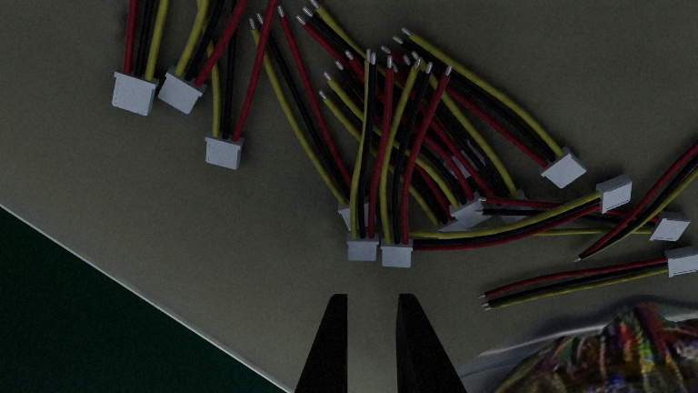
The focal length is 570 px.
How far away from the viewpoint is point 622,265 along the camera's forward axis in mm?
134

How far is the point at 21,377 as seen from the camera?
185 millimetres

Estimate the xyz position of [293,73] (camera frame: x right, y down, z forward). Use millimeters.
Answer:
(-10, -22, 102)

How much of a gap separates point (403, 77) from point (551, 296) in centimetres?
7.7

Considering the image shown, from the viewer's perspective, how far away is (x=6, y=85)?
0.341 feet

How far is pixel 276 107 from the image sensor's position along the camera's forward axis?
107 mm

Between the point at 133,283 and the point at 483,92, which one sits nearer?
the point at 483,92

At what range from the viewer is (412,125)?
0.102 meters

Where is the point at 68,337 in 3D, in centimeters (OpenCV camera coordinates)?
(-8.3, 4.2, 17.0)

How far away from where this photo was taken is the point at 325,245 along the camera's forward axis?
5.21 inches

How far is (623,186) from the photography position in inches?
4.51

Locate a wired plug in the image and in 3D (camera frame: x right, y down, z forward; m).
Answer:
(359, 250), at (0.002, 0.012, 0.124)

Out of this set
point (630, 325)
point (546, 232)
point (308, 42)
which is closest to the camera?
point (308, 42)

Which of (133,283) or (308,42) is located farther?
(133,283)

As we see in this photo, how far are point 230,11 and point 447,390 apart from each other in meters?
0.071

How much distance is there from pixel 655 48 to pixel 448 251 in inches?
2.35

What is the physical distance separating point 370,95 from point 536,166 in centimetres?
4.2

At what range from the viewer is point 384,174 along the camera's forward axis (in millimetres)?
111
